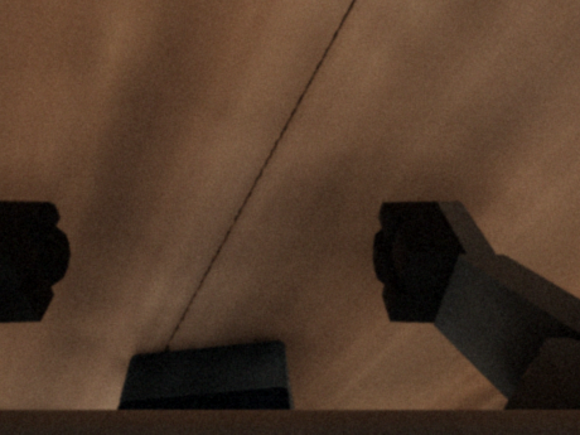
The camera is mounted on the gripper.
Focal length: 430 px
### What's the horizontal offset of the spot at pixel (479, 83) from the tool tip in this view? Reply in plain English.
I need to move sideways to line up with the spot at pixel (479, 83), and the move is 6.2 centimeters right.

### The spot at pixel (136, 96) left of the gripper?
Yep.

### Find the left/right offset of the spot at pixel (261, 289) relative to the tips of the gripper. Reply in plain English.
The lateral offset of the spot at pixel (261, 289) from the gripper fingertips is 0.9 centimeters right.

### How far away from the viewer does the spot at pixel (136, 96) sit? Reply in plain English.
The spot at pixel (136, 96) appears at a camera distance of 10.4 centimeters.

### After going 1 centimeter forward, am I still short of the spot at pixel (479, 83)?
Yep.

### Advance the TCP 6.3 centimeters along its approach direction: would it remain short of the spot at pixel (261, 289)?
Nope.

